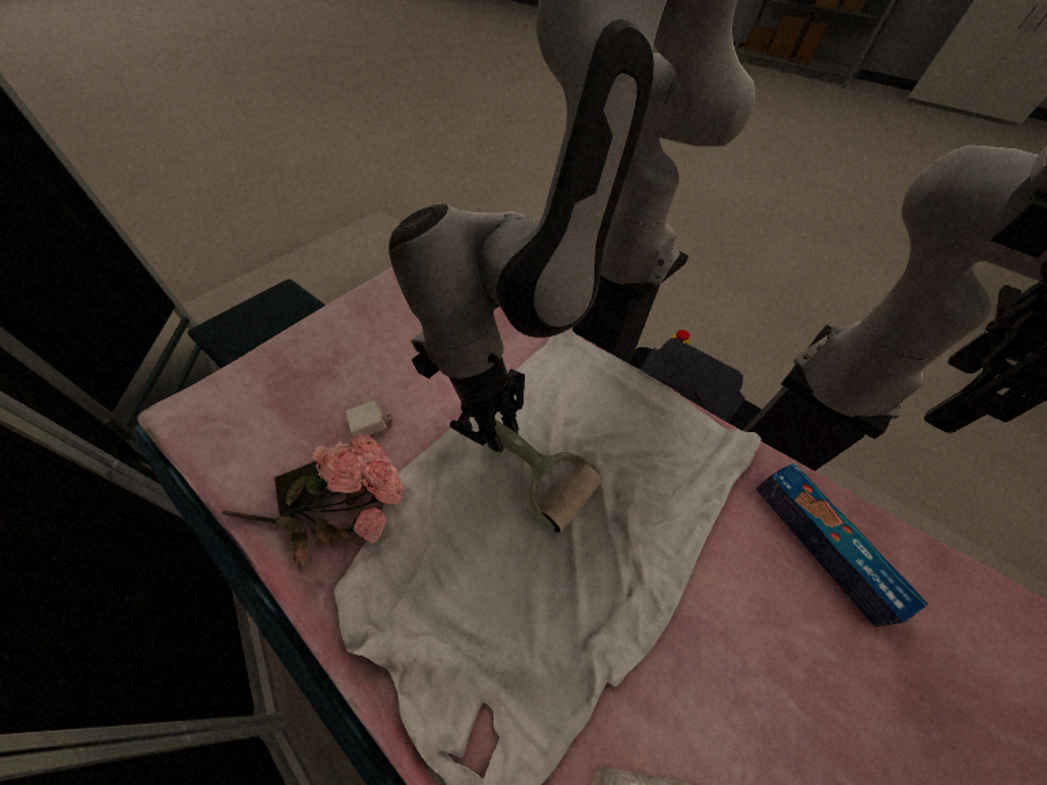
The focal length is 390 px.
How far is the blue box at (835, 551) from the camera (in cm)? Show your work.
True span ≈ 6.9 cm
Opposite edges: (821, 565), (858, 531)
Span in pixels = √((858 − 821)² + (565 − 531)²) = 50 px
Distance from the camera = focal length × true span / span in pixels = 390 × 6.9 / 50 = 53.8 cm
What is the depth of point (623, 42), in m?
0.30
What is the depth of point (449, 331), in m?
0.44
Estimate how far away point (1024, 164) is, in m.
0.44
